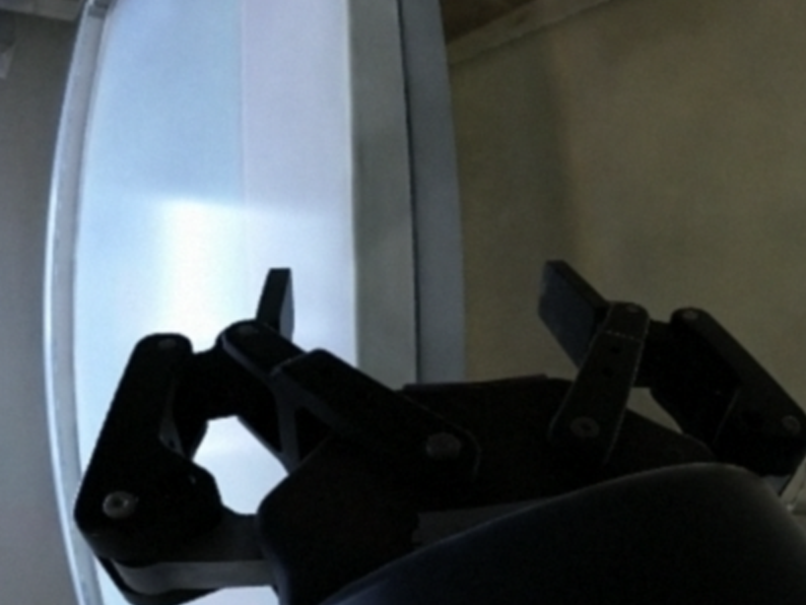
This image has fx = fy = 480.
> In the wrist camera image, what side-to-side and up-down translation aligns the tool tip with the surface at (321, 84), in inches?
1.4 inches left, 2.5 inches up.
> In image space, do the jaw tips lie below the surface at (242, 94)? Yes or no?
Yes.
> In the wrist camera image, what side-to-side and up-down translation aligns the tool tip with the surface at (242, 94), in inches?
3.4 inches left, 2.2 inches up.
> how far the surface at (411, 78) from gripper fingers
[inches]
4.5 inches.
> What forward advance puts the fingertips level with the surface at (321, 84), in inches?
3.0 inches.
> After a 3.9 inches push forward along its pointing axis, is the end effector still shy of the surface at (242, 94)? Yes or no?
Yes.
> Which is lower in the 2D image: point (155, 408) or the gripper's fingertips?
Point (155, 408).
